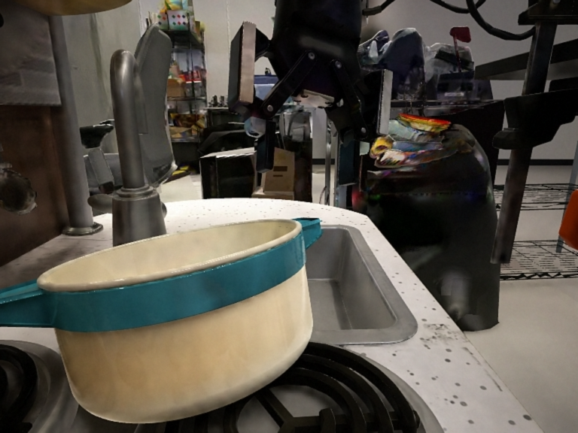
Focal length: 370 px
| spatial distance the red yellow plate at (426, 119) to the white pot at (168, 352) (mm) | 1098 |
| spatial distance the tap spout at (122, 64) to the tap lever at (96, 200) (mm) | 137 |
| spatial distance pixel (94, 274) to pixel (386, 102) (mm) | 260 |
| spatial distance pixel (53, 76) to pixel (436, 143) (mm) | 909 |
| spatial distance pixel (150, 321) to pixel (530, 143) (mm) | 357 |
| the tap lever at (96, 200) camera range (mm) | 368 |
